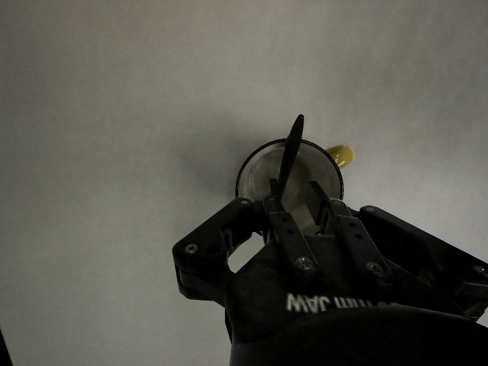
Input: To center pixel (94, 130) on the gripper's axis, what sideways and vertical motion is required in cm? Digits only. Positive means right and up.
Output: -25.7, 3.7
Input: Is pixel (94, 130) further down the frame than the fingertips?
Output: no
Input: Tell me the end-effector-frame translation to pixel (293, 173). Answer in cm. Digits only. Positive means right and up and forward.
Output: 1.5, -1.2, 7.4
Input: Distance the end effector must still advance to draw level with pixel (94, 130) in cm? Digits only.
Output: 9.0
